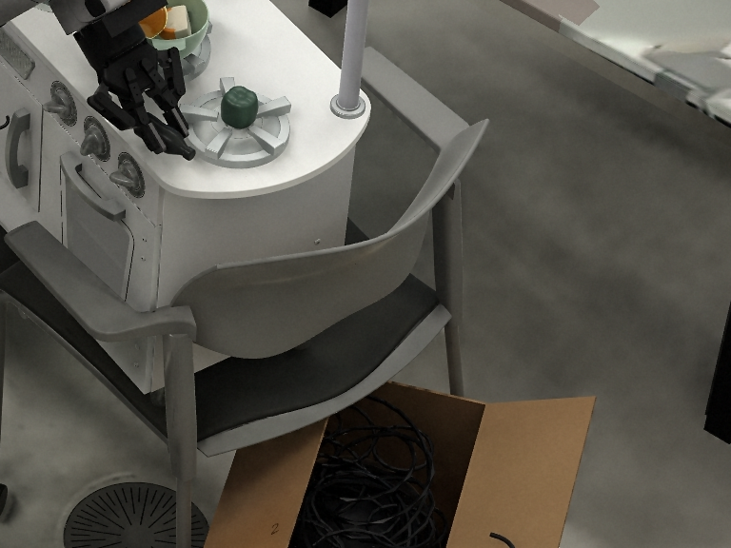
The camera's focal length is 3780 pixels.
viewer distance to the dark green toy pepper seen at (234, 111): 4.5 m
the spot at (70, 458) range from camera: 5.4 m
camera depth of the spot at (506, 66): 6.0 m
farther of the spot at (285, 254) and the spot at (516, 73): the spot at (516, 73)
farther one between the spot at (563, 444) and the spot at (716, 233): the spot at (716, 233)
the spot at (664, 453) camera range: 5.5 m
point-to-point distance the spot at (516, 73)–the dark green toy pepper seen at (234, 111): 1.6 m
estimated 3D distance, the spot at (285, 254) to the spot at (716, 233): 1.2 m
